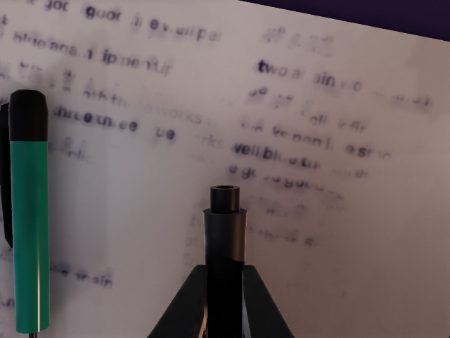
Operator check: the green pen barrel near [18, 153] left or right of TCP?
left
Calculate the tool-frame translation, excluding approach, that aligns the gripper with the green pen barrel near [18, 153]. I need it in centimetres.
left by 6.7, up by 1.7
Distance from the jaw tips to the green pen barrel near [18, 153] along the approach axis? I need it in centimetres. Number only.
3.7
